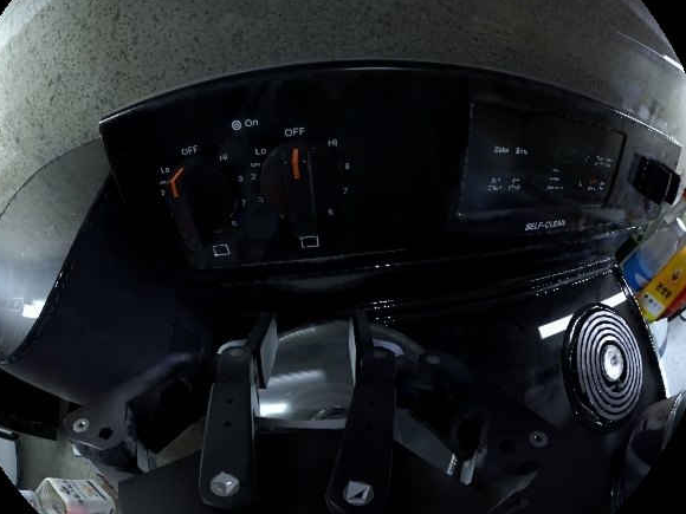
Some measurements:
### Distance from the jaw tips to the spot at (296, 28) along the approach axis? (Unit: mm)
It's 99 mm.

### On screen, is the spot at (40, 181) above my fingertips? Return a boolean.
True.

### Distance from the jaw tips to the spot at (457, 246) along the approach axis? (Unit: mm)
It's 95 mm.

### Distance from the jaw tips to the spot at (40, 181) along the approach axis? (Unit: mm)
It's 74 mm.

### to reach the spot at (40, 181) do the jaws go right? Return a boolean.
False

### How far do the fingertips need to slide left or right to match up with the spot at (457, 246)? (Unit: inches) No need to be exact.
Just about 5 in to the right.

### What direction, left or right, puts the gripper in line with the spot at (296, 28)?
Left, no doubt.

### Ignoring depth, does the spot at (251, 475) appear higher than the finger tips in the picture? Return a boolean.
False.

